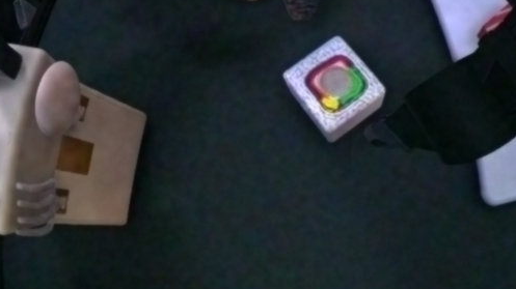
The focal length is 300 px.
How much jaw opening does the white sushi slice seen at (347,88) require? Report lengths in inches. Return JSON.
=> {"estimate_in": 1.4}
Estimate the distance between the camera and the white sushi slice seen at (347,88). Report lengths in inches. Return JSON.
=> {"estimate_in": 5.3}
